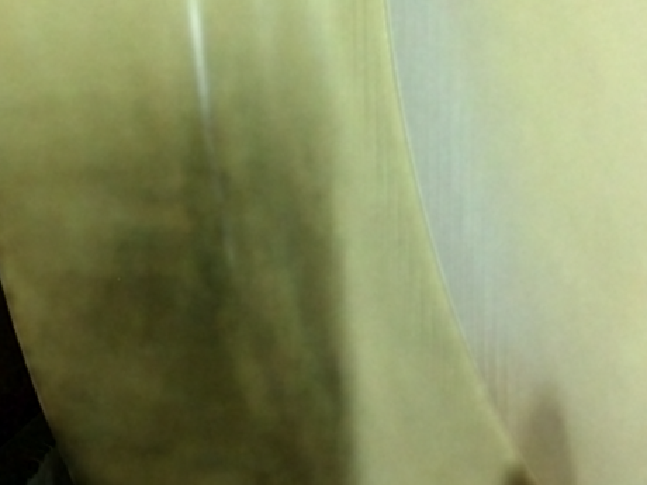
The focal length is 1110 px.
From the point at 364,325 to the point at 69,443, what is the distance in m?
0.026

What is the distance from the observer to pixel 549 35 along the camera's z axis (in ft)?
0.431

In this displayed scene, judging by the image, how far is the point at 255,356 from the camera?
8.5 cm

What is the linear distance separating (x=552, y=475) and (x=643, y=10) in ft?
0.246

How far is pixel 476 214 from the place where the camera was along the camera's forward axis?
11.1 cm

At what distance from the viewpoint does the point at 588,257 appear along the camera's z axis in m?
0.134

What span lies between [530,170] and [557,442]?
29mm

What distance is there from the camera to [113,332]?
85 mm

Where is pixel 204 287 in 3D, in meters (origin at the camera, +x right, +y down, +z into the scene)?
(-0.009, 0.003, 0.083)

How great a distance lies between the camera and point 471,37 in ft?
0.374

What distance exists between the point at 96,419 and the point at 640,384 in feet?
0.268

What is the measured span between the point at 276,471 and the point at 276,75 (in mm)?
31

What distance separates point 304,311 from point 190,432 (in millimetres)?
13

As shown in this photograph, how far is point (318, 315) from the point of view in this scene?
8.7 cm

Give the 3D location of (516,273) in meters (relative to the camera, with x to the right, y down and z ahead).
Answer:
(0.020, 0.003, 0.117)

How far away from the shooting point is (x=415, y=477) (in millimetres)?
95

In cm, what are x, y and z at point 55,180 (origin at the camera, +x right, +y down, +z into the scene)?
(-2.0, -0.5, 8.4)

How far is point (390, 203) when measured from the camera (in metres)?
0.096
